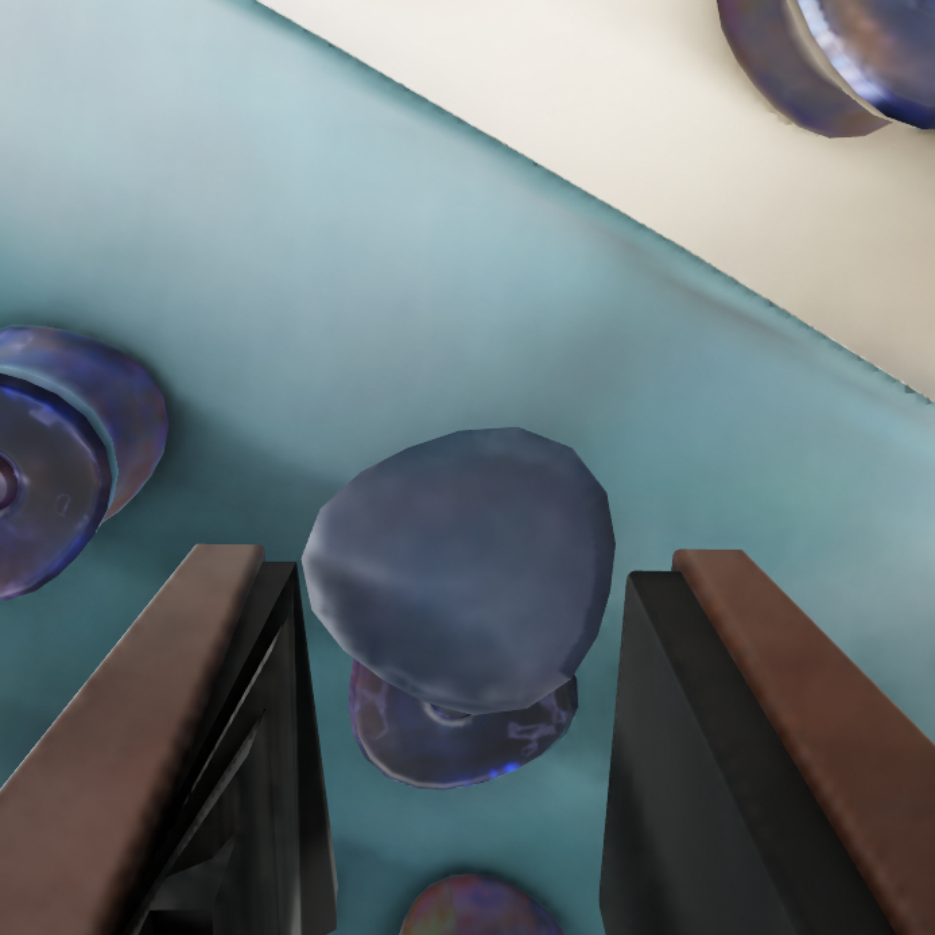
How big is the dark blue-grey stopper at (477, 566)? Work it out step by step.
True size ~ 1.9 cm
Edges: (322, 507), (603, 614)
Size in pixels = sqrt((603 - 322)**2 + (614 - 507)**2) = 301 px
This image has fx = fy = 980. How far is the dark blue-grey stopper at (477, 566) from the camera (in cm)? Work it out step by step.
Depth = focal length * true size / size in pixels = 980 * 1.9 / 301 = 6.2 cm
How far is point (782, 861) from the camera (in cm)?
3.4
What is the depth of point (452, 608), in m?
0.063
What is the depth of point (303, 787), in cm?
6.1
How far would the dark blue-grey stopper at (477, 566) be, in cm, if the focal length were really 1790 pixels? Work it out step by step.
Depth = focal length * true size / size in pixels = 1790 * 1.9 / 301 = 11.3 cm
